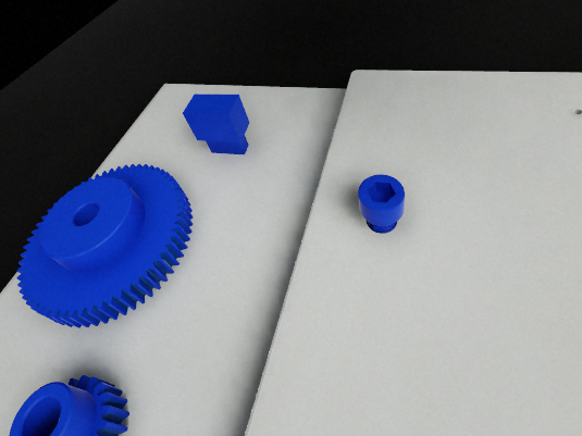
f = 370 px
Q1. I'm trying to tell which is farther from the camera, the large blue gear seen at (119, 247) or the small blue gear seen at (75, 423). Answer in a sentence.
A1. Of the pair the large blue gear seen at (119, 247) and the small blue gear seen at (75, 423), the one farther out is the large blue gear.

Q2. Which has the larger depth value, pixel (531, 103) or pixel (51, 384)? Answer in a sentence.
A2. When pixel (531, 103) and pixel (51, 384) are compared by camera distance, the farther is pixel (531, 103).

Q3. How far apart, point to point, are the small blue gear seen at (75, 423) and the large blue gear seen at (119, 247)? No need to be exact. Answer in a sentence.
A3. The large blue gear seen at (119, 247) lies at a distance from the small blue gear seen at (75, 423) of about 5 cm.

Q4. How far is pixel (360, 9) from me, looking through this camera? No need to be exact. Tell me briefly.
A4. The camera's distance to pixel (360, 9) comes out to 22 cm.

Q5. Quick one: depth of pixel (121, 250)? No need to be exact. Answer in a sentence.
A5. From where the picture was taken, pixel (121, 250) is about 13 cm away.

